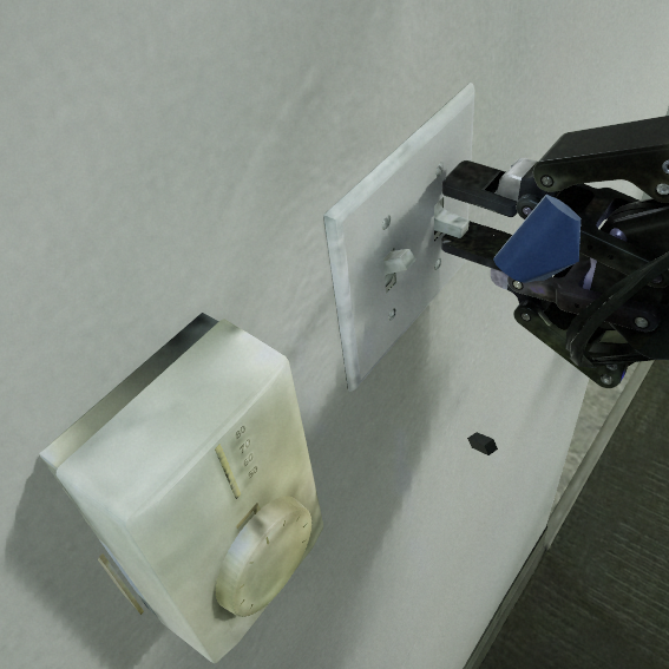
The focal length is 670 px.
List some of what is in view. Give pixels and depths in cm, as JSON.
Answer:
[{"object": "light switch plate", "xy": [404, 204], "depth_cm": 31.1}, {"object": "thermostat dial", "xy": [238, 581], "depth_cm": 22.4}]

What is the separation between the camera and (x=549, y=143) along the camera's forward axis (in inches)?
17.98

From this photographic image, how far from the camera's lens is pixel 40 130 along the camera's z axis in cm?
15.5

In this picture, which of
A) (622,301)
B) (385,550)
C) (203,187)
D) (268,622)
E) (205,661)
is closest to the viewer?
(203,187)

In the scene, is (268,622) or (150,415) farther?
(268,622)

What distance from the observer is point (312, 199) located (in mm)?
258

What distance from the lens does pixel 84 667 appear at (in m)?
0.257

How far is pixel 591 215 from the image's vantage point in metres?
0.286

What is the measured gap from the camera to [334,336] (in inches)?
12.45

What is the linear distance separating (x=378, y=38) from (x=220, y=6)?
0.085 m

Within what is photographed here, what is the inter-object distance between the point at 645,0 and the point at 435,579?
56.8cm

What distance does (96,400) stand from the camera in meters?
0.206

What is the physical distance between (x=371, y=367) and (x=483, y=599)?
2.859 feet

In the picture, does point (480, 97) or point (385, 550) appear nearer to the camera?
point (480, 97)

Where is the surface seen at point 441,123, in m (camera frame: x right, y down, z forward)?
(0.049, -0.097, 0.310)

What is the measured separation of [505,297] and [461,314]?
0.082 meters

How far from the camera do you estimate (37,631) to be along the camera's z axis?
0.741 feet

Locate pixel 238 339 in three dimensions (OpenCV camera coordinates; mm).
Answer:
(-31, 1, 217)
